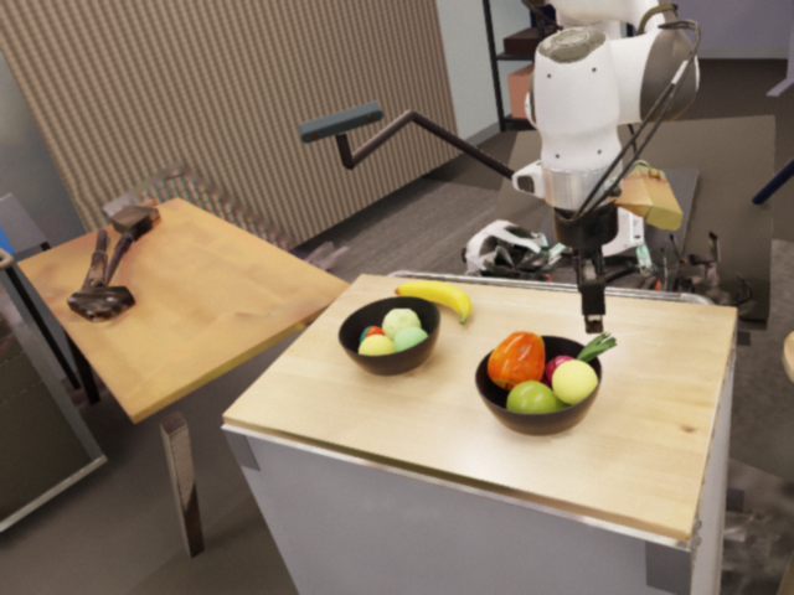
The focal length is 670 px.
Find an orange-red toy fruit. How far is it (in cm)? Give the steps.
Pixel: (512, 365)
Endpoints: (488, 361), (544, 361)
Apparent size = 544 - 488 = 56 px
Physical size ≈ 7.7 cm
Depth = focal length · physical size / apparent size = 670 · 7.7 / 56 = 92.1 cm
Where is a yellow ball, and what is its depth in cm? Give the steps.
Pixel: (565, 384)
Endpoints: (557, 396), (588, 365)
Apparent size = √((588 - 557)² + (396 - 365)²) = 44 px
Physical size ≈ 5.7 cm
Depth = focal length · physical size / apparent size = 670 · 5.7 / 44 = 86.8 cm
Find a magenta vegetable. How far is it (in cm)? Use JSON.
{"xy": [589, 352], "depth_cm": 89.4}
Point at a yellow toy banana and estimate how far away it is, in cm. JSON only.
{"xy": [462, 308], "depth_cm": 116.6}
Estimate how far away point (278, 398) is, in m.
1.093
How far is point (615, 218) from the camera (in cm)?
76.9
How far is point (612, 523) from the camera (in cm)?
78.1
